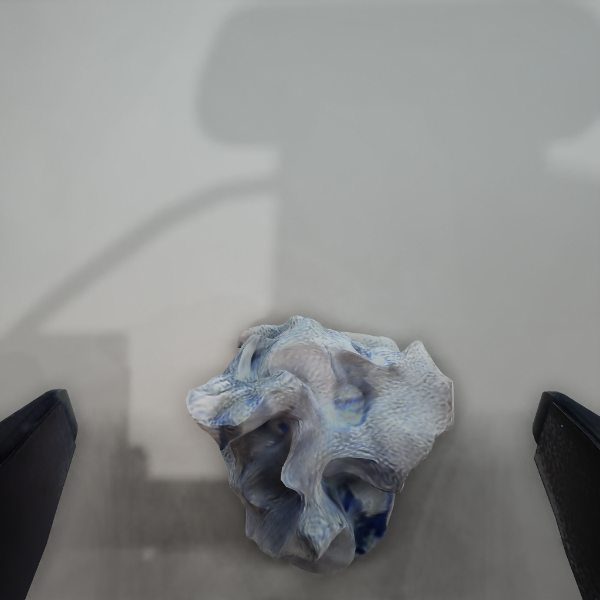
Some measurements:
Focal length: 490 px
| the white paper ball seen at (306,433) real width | 3.3 cm |
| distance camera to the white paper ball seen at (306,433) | 7.0 cm |
